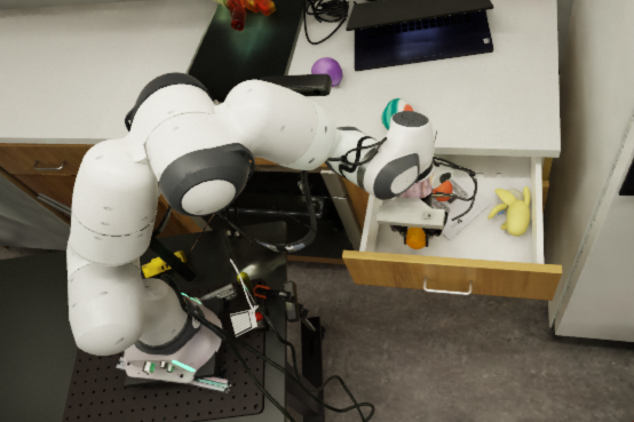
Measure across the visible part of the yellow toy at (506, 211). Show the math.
Physical span ≈ 8.9 cm
Endpoints: (490, 211), (529, 211)
Span in pixels = 529 − 490 = 39 px
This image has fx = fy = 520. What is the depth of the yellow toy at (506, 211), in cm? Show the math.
Distance = focal length × physical span / span in pixels = 520 × 8.9 / 39 = 118.7 cm
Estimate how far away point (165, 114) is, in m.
0.662
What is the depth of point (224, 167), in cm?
63.7
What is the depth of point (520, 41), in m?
1.333
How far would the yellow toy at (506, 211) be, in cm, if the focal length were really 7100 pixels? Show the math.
Distance = focal length × physical span / span in pixels = 7100 × 8.9 / 39 = 1620.3 cm
